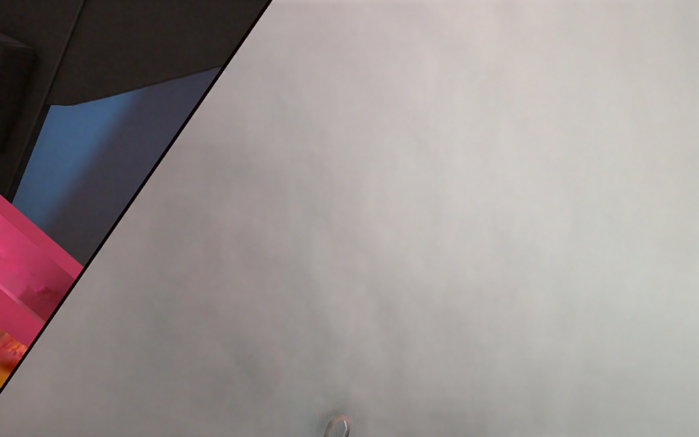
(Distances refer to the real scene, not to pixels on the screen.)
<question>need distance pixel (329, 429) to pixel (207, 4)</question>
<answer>0.68 m</answer>
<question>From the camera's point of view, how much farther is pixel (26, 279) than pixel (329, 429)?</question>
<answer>0.08 m</answer>
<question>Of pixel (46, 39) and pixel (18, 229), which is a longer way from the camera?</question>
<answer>pixel (46, 39)</answer>
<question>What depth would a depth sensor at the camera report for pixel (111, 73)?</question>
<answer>0.76 m</answer>
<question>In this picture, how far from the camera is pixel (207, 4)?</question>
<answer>0.75 m</answer>
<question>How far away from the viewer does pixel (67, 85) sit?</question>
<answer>0.76 m</answer>
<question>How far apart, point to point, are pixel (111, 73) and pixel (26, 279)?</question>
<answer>0.59 m</answer>
